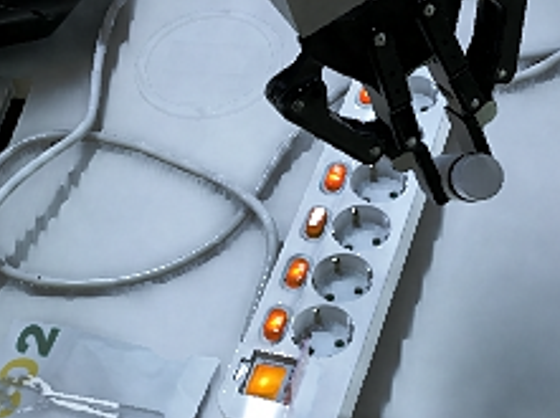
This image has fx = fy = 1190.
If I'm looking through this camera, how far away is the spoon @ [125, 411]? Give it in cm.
74
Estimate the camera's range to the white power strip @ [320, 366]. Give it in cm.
70
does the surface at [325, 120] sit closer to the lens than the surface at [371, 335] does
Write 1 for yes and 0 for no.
1
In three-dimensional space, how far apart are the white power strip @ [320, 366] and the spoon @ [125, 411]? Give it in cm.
13
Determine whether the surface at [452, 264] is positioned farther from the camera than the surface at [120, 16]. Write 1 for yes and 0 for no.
0
